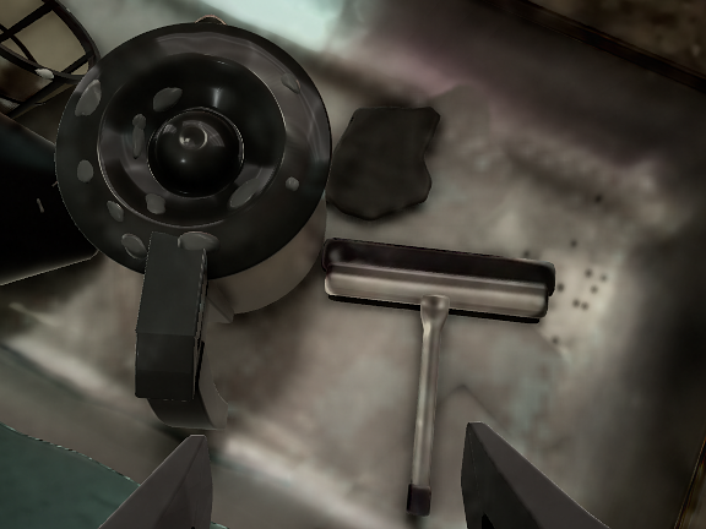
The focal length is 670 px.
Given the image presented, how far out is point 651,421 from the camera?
0.36 meters

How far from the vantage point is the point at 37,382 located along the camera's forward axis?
0.39 m

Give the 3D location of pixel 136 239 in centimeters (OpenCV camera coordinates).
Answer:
(-9.8, -1.1, 29.9)

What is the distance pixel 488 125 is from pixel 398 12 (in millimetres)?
98

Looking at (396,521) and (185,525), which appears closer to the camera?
(185,525)

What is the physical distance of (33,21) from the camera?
1.502 feet

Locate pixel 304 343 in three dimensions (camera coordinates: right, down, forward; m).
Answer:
(-0.031, 0.051, 0.425)

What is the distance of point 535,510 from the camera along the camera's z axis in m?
0.08

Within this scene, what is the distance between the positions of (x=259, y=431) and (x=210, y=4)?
29.2cm

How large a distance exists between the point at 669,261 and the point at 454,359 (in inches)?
5.80

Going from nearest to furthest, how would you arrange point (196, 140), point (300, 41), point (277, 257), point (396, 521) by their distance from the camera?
1. point (196, 140)
2. point (277, 257)
3. point (396, 521)
4. point (300, 41)

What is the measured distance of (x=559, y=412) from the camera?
1.372ft

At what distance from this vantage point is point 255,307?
41.3cm

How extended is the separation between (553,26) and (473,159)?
0.12 meters

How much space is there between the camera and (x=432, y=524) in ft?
1.32

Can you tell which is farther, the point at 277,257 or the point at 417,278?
the point at 417,278

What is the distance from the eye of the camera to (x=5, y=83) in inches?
15.45
